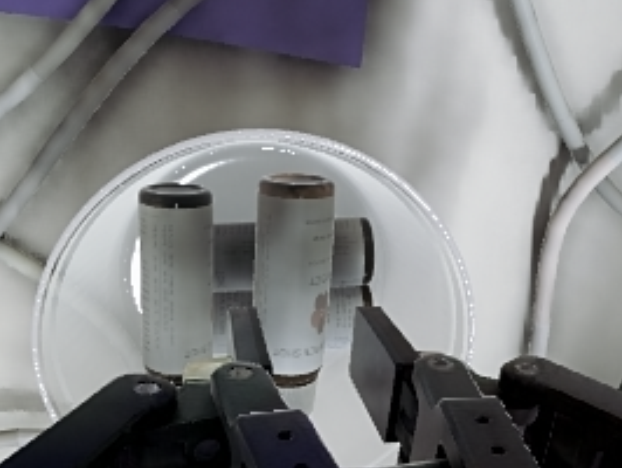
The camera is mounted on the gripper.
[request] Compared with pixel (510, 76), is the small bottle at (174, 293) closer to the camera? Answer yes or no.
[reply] Yes
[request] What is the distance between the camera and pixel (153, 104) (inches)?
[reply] Close to 8.3 inches.
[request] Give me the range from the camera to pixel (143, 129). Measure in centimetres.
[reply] It's about 21.4 centimetres away.
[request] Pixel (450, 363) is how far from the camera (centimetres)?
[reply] About 13.0 centimetres.
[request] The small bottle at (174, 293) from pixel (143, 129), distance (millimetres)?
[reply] Best guess: 68 millimetres.
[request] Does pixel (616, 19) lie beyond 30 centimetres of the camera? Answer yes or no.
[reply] No
